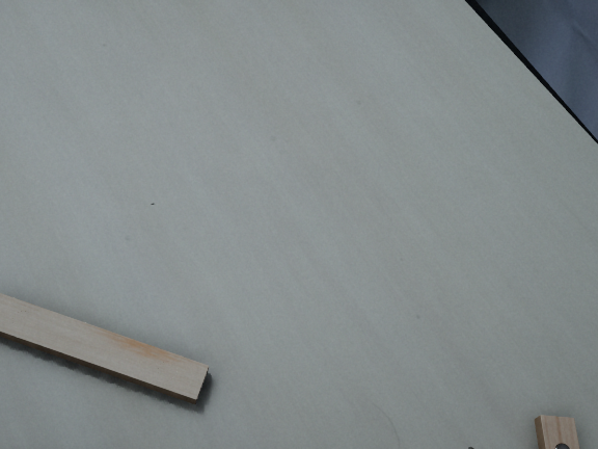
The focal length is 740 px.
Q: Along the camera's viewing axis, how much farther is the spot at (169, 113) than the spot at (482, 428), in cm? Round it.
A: 7 centimetres.
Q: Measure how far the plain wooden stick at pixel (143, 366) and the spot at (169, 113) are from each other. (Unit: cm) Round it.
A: 16 centimetres.
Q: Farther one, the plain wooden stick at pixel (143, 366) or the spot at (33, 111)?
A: The spot at (33, 111).
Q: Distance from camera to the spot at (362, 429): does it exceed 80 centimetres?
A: Nope.
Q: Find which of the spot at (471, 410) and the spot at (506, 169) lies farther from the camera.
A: The spot at (506, 169).
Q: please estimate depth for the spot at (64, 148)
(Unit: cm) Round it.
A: 40 centimetres.
